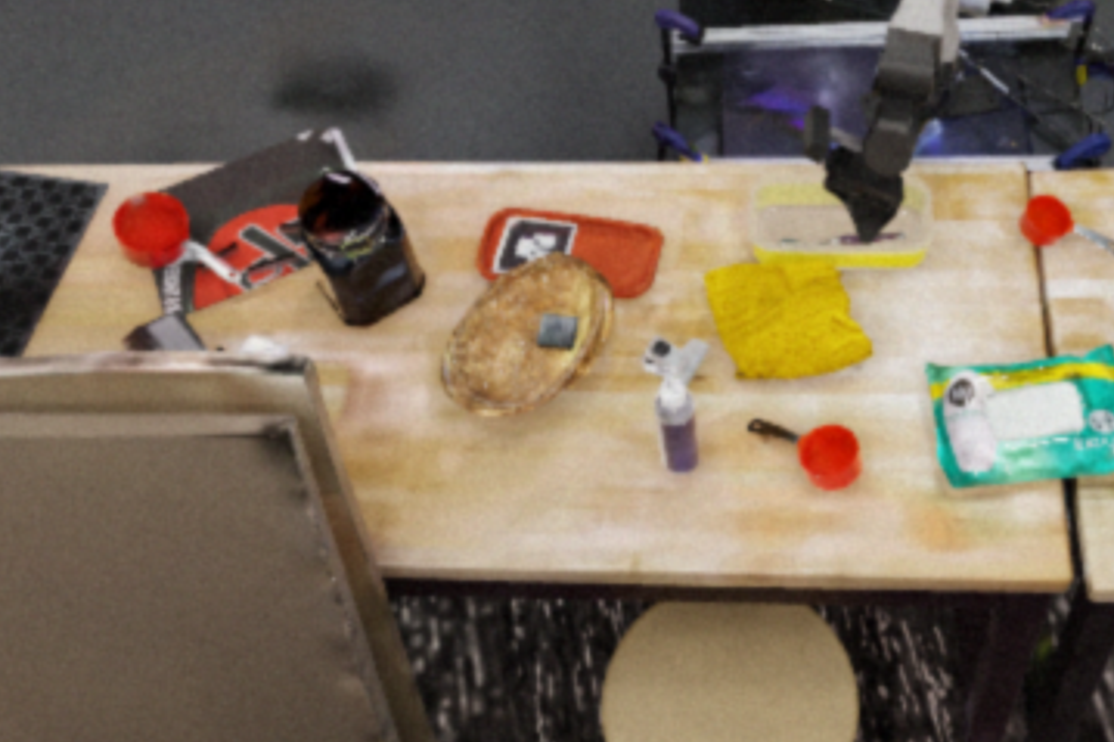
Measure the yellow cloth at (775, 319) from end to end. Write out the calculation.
True span: about 16.9 cm
Edge pixels: (720, 334), (849, 301)
Span in pixels = sqrt((849 - 720)^2 + (334 - 301)^2) = 133 px
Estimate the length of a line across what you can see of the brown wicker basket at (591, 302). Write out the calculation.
True span: about 22.1 cm
Edge pixels: (483, 403), (572, 254)
Span in pixels = sqrt((572 - 483)^2 + (403 - 254)^2) = 174 px
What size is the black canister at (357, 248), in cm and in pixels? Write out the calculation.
True span: about 21.2 cm
Edge pixels: (319, 172), (390, 314)
Span in pixels = sqrt((390 - 319)^2 + (314 - 172)^2) = 159 px
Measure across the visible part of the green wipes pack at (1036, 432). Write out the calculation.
True span: about 14.8 cm
Edge pixels: (1029, 360), (1041, 480)
Span in pixels = sqrt((1041 - 1029)^2 + (480 - 360)^2) = 121 px
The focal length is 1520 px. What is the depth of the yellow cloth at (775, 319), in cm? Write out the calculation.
Depth = focal length * true span / span in pixels = 1520 * 16.9 / 133 = 193.1 cm
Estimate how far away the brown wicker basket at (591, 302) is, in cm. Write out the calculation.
Depth = focal length * true span / span in pixels = 1520 * 22.1 / 174 = 193.1 cm
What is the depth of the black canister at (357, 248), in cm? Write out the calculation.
Depth = focal length * true span / span in pixels = 1520 * 21.2 / 159 = 202.7 cm
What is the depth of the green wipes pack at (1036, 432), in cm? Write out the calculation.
Depth = focal length * true span / span in pixels = 1520 * 14.8 / 121 = 185.9 cm
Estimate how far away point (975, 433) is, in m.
1.797
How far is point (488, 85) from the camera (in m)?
3.529
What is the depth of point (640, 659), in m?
2.018
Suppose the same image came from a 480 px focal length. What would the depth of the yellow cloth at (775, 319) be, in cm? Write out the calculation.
Depth = focal length * true span / span in pixels = 480 * 16.9 / 133 = 61.0 cm
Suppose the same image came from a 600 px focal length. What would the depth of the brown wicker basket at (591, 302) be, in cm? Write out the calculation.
Depth = focal length * true span / span in pixels = 600 * 22.1 / 174 = 76.2 cm
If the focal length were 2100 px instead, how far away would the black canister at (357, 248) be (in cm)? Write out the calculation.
Depth = focal length * true span / span in pixels = 2100 * 21.2 / 159 = 280.0 cm
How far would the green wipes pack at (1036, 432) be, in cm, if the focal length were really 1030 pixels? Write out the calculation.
Depth = focal length * true span / span in pixels = 1030 * 14.8 / 121 = 126.0 cm
